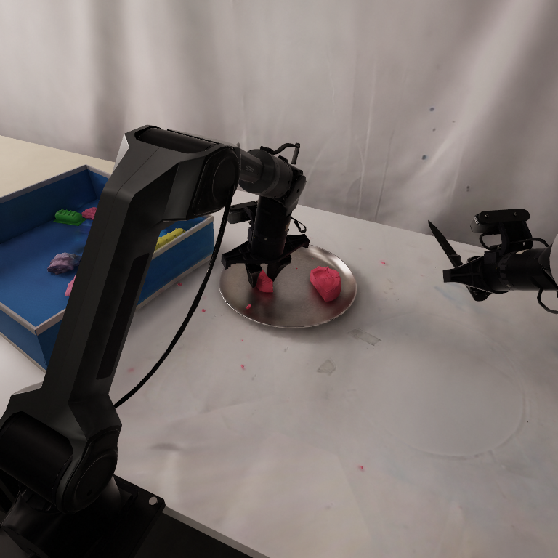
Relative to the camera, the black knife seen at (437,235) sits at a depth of 0.834 m.
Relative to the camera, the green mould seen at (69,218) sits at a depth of 0.951 m.
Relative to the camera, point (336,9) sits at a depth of 0.897 m.
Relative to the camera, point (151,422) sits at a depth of 0.580 m.
